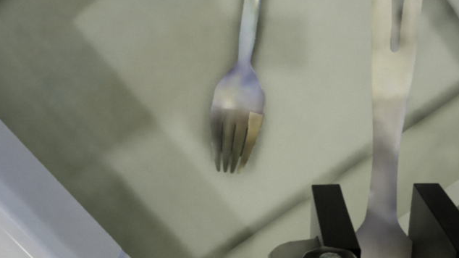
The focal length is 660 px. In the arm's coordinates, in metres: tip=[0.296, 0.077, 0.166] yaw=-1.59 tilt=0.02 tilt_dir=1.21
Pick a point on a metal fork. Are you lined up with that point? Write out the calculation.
Metal fork: at (229, 96)
Going straight down, the gripper lands at: (312, 42)
Gap right in the image ≈ -0.051 m
Gap up in the image ≈ -0.033 m
Image right, in the arm's axes = (cos(yaw), sin(yaw)) = (cos(-1.59), sin(-1.59)) = (-0.019, -1.000)
Image up, in the arm's axes = (-sin(yaw), cos(yaw)) = (1.000, -0.019)
Move = gap right × image right + gap up × image up = -0.051 × (-0.019, -1.000) + (-0.033) × (1.000, -0.019) = (-0.032, 0.052) m
Target = tip + move = (0.296, 0.077) + (-0.032, 0.052) = (0.264, 0.129) m
Length of the move = √((-0.032)² + 0.052²) = 0.061 m
Lined up (within 0.02 m)? 0.061 ≥ 0.02, so no
